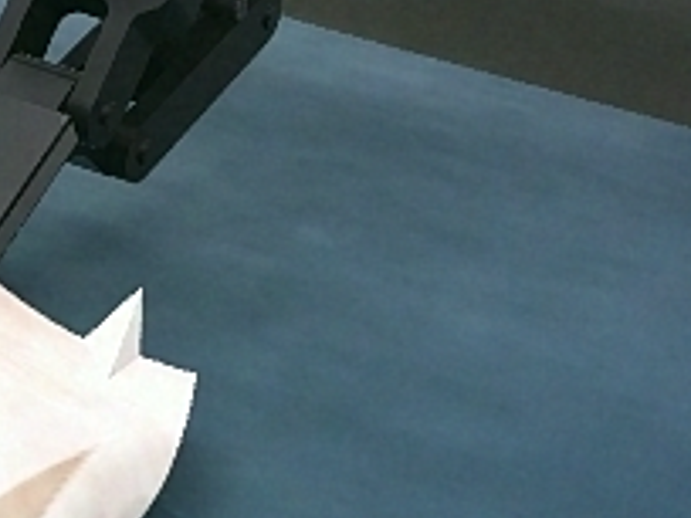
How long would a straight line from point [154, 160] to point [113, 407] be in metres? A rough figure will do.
0.10 m.
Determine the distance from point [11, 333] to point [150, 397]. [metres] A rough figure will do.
0.02 m.
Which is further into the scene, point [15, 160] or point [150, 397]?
Point [15, 160].
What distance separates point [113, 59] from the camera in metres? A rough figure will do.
0.32 m.
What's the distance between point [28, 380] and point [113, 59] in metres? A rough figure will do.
0.09 m.
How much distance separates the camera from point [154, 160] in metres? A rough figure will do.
0.34 m.
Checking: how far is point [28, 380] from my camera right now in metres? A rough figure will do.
0.24 m.
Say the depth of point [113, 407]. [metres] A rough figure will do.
0.25 m.
